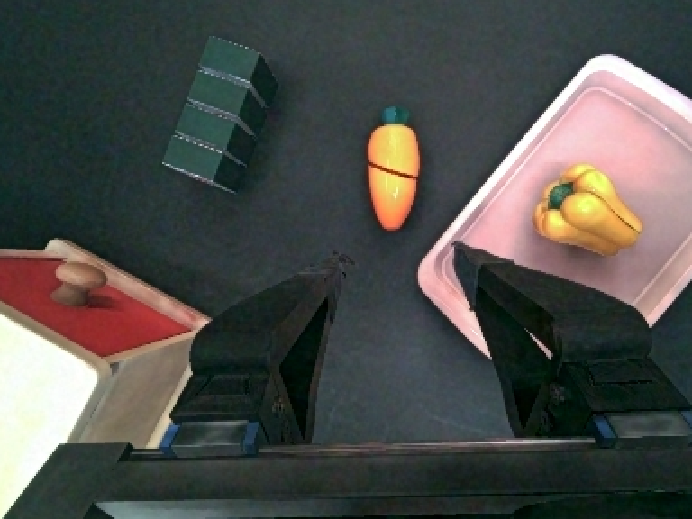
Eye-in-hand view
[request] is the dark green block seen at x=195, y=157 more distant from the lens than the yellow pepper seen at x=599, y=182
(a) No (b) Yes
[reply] b
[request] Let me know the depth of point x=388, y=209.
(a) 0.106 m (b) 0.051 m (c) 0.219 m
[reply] c
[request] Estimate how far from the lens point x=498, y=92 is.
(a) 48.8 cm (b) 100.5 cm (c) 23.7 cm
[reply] c
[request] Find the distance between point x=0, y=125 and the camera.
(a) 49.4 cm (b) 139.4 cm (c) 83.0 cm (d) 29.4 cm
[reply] d
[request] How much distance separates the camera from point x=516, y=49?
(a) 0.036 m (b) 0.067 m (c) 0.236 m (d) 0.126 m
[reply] c
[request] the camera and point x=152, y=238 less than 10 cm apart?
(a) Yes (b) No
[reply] b
